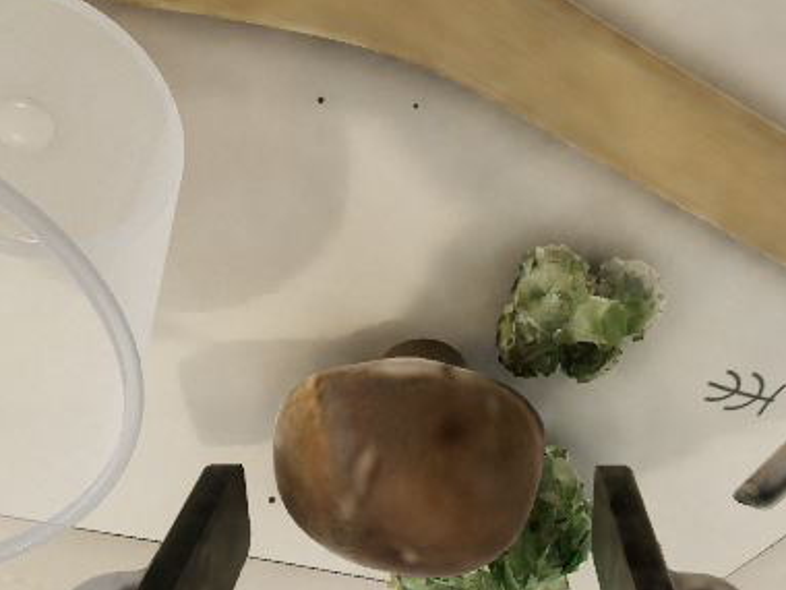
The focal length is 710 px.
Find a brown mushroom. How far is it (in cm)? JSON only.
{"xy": [425, 431], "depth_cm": 13.3}
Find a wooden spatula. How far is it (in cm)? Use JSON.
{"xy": [478, 15], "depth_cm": 12.1}
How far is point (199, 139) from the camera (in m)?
0.13
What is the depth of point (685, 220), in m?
0.16
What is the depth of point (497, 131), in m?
0.14
